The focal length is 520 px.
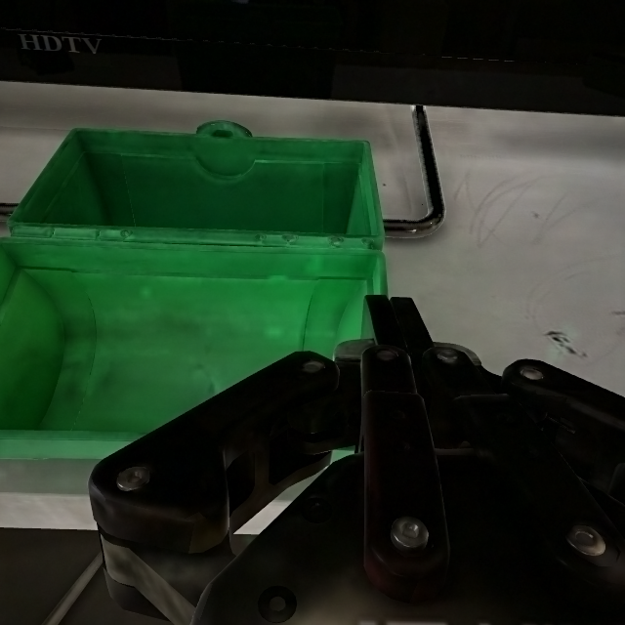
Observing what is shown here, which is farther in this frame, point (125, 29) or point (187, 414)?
point (125, 29)

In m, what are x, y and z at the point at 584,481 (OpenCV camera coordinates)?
(0.048, 0.030, 0.092)

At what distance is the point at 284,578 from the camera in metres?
0.072

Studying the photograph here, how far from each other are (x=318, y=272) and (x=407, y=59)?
201 mm

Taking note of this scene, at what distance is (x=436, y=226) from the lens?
0.968ft

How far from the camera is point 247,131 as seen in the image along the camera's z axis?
0.791ft

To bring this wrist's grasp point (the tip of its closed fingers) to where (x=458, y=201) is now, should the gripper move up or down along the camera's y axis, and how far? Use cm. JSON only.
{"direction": "up", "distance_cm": 7.4}

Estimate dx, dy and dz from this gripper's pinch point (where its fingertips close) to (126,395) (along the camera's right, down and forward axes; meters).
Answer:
(-0.092, 0.027, 0.020)

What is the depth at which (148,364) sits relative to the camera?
0.199 metres

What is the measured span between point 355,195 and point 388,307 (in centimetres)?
10.6

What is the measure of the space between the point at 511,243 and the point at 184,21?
0.764ft

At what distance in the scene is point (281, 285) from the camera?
0.643ft

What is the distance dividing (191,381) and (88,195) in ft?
0.375

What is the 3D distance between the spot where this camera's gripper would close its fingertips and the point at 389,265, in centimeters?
11.5

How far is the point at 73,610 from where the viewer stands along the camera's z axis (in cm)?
33.2

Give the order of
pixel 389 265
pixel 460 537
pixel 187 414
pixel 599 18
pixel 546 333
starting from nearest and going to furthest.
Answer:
pixel 460 537 → pixel 187 414 → pixel 546 333 → pixel 389 265 → pixel 599 18

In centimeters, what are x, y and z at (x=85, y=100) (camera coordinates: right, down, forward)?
(-17.7, -16.6, 40.6)

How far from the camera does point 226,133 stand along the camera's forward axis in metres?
0.243

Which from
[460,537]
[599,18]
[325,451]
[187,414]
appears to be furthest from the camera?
[599,18]

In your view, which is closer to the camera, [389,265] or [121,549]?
[121,549]

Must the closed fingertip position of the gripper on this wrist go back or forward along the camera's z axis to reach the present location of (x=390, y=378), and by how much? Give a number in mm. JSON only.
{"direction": "back", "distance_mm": 56}

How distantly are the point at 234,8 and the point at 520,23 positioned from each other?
0.170 m

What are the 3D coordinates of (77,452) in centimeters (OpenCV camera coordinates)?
(-6.9, 4.1, 15.2)

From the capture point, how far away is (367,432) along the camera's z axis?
0.092 m

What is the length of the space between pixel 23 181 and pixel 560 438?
12.86 inches

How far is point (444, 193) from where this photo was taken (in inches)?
13.22

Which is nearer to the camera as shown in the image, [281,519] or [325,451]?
[281,519]
